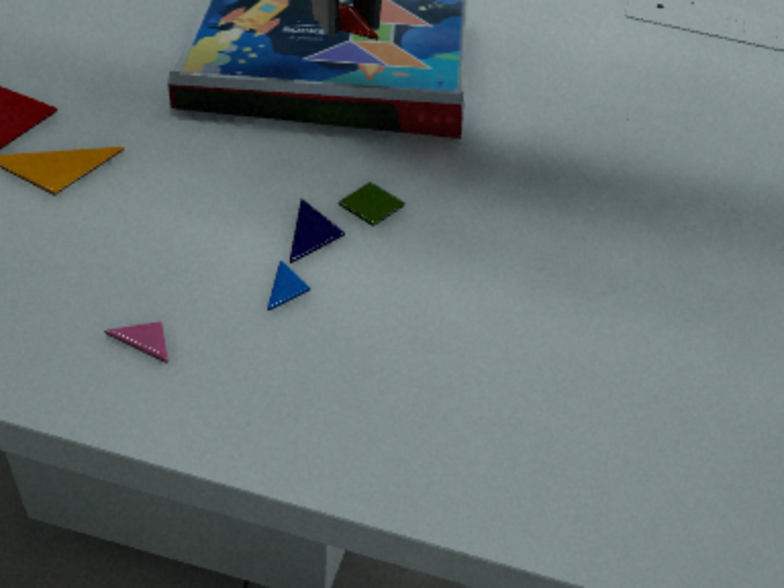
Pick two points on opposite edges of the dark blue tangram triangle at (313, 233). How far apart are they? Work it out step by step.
True span: about 2.5 cm
Opposite edges: (296, 230), (339, 238)
Span in the image = sqrt((339 - 296)^2 + (238 - 230)^2) = 44 px
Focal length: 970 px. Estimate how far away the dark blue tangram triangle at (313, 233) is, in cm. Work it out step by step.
Distance = focal length * true span / span in the image = 970 * 2.5 / 44 = 55.1 cm
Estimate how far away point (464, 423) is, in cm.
48.5
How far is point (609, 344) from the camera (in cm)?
53.6
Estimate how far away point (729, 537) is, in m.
0.454
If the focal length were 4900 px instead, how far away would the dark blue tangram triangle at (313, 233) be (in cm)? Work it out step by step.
Distance = focal length * true span / span in the image = 4900 * 2.5 / 44 = 278.4 cm
